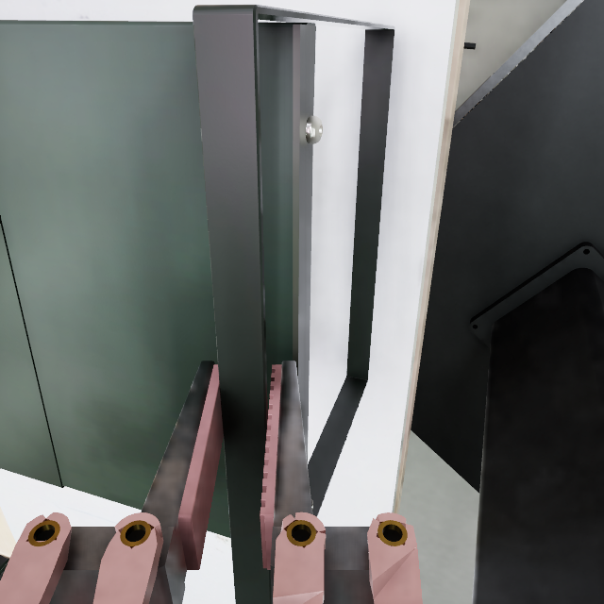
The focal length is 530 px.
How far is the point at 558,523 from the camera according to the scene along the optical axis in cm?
36.1

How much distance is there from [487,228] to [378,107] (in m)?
0.398

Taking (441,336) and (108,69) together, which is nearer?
(108,69)

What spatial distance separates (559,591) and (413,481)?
41.60 inches

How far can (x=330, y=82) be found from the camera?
29.9 cm

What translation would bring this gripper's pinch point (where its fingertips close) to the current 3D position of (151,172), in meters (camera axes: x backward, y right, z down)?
(-0.008, -0.033, -0.072)

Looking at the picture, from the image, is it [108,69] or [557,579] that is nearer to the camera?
[108,69]

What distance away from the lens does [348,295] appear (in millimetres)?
363

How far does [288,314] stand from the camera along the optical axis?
0.594 feet

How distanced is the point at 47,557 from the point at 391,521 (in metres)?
0.068

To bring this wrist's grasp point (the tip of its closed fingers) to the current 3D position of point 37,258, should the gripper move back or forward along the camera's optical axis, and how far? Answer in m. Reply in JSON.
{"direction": "forward", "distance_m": 0.040}

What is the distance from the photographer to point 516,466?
0.437m

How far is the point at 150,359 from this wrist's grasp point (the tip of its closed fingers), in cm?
6.1

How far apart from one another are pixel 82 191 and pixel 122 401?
0.090 m

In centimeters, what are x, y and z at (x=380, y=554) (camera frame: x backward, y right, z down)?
(-10.3, 1.5, 4.9)

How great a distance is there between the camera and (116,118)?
172 millimetres

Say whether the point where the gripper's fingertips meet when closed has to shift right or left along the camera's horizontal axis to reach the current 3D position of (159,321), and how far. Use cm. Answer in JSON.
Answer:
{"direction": "left", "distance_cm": 3.7}

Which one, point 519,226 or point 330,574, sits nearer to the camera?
point 330,574

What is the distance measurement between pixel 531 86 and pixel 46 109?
51.5 cm

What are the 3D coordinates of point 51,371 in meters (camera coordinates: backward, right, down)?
(-0.233, -0.110, 0.031)

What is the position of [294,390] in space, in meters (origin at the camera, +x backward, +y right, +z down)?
(-0.153, -0.002, 0.025)

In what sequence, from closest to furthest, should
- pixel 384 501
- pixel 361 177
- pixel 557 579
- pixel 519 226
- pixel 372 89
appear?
pixel 372 89, pixel 361 177, pixel 557 579, pixel 384 501, pixel 519 226

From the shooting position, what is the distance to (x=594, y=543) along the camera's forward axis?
12.91 inches

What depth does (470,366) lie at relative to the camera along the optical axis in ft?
2.405

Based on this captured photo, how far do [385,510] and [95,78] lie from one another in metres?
0.403

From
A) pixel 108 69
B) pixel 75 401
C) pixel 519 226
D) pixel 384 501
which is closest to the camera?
pixel 108 69

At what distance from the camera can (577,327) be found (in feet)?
1.698
